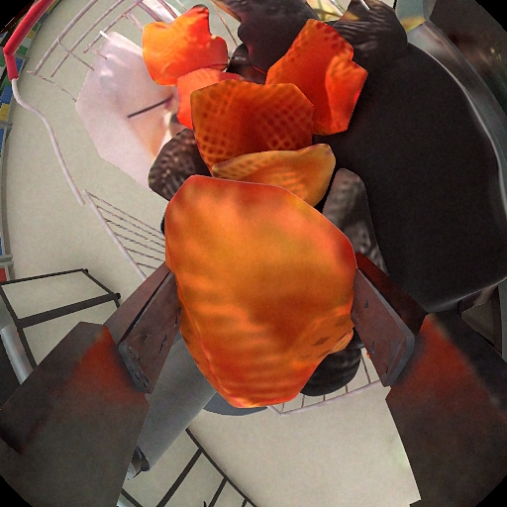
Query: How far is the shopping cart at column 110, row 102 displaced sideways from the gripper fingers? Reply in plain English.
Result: 253 mm to the left or so.
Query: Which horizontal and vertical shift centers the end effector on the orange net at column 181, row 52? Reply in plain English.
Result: Slide 102 mm to the left and 196 mm up.
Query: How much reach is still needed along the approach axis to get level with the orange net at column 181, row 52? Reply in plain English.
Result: I'd say 225 mm.
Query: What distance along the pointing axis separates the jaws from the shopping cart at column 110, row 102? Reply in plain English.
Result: About 287 mm along the axis.
